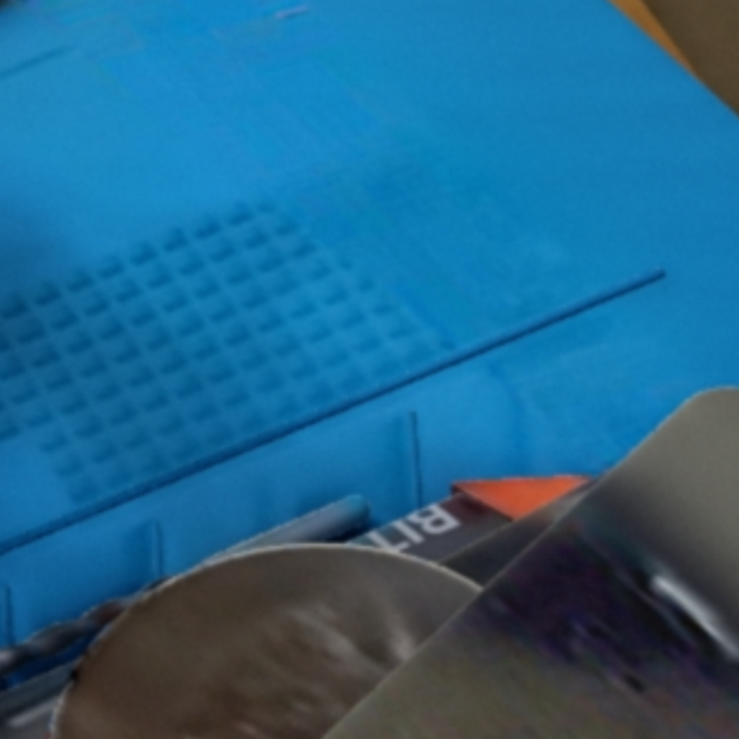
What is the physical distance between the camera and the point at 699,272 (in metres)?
1.282

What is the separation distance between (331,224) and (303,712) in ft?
0.758

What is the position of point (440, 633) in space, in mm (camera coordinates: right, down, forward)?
(13, 47, 1051)

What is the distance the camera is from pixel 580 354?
4.157 feet

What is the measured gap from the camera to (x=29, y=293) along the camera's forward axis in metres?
1.286

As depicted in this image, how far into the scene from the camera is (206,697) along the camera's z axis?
3.570 feet

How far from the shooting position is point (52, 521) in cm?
124.0

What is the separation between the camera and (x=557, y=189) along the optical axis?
130.1cm

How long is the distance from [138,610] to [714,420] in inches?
4.40

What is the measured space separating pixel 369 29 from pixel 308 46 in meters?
0.015

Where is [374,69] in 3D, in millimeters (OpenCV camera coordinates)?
(1, -67, 1328)

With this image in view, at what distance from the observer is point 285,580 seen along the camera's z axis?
1104 millimetres

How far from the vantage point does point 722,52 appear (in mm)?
1538

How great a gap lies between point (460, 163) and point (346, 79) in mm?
37

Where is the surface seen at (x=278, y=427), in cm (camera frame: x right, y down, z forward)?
(-1.9, 1.2, 125.5)

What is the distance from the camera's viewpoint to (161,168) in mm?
1310
